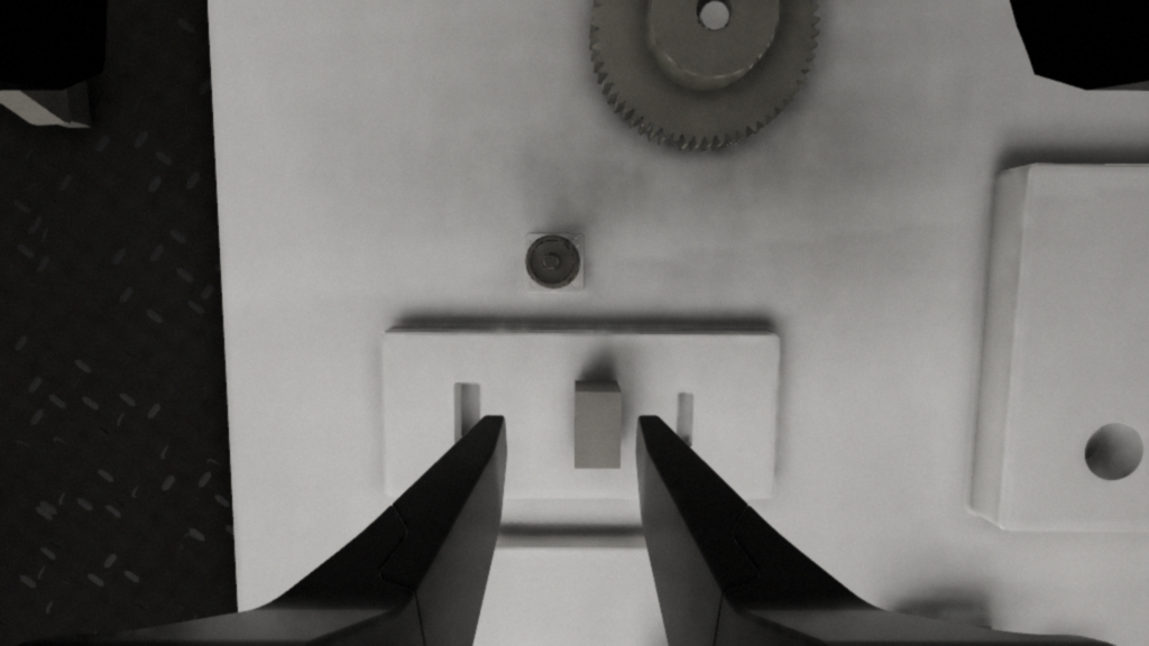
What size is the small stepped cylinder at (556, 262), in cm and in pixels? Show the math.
Physical size ≈ 1.4 cm
Edges: (525, 262), (580, 262)
Size in pixels = 580 − 525 = 55 px
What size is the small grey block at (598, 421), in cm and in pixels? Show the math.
Physical size ≈ 2.5 cm
Edges: (598, 380), (598, 468)
Size in pixels = 468 − 380 = 88 px
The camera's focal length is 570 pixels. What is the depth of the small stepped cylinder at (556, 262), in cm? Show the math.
Distance = focal length × physical size / size in pixels = 570 × 1.4 / 55 = 14.5 cm
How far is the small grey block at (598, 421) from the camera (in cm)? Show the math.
Distance = focal length × physical size / size in pixels = 570 × 2.5 / 88 = 16.2 cm
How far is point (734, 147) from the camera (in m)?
0.17
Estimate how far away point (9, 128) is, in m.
0.17
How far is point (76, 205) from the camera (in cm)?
17.7
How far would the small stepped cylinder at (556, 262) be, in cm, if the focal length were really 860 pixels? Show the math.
Distance = focal length × physical size / size in pixels = 860 × 1.4 / 55 = 21.9 cm
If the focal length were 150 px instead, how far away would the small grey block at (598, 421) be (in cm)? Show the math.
Distance = focal length × physical size / size in pixels = 150 × 2.5 / 88 = 4.3 cm
